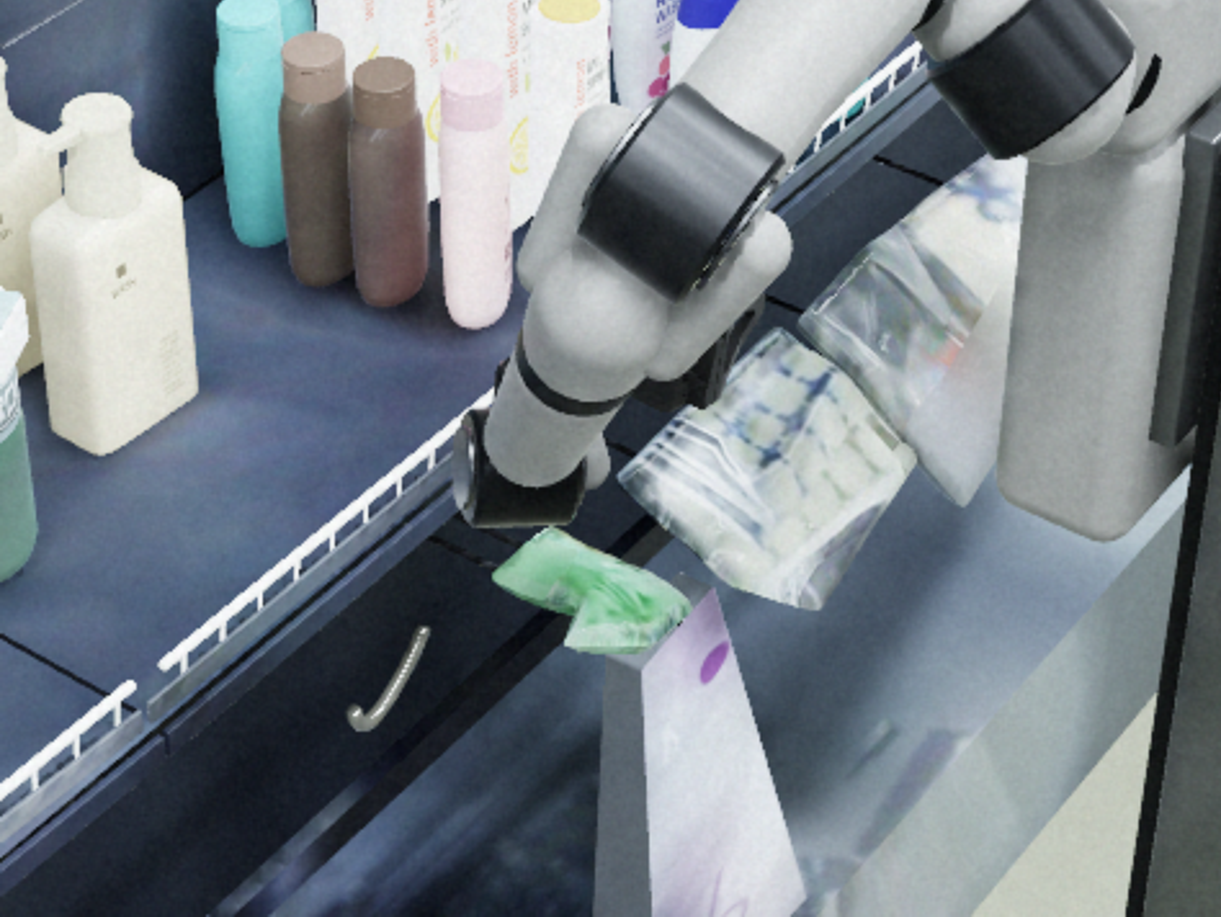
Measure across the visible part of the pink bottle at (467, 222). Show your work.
Physical span ≈ 4.4 cm
Opposite edges: (440, 223), (510, 221)
Span in the image = √((510 - 440)² + (223 - 221)²) = 70 px
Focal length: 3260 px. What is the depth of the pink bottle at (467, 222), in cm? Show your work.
Distance from the camera = focal length × physical span / span in the image = 3260 × 4.4 / 70 = 204.9 cm
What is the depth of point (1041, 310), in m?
1.884
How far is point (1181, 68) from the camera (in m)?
1.764
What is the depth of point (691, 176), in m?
1.478
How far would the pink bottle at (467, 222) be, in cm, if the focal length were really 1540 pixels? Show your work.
Distance from the camera = focal length × physical span / span in the image = 1540 × 4.4 / 70 = 96.8 cm
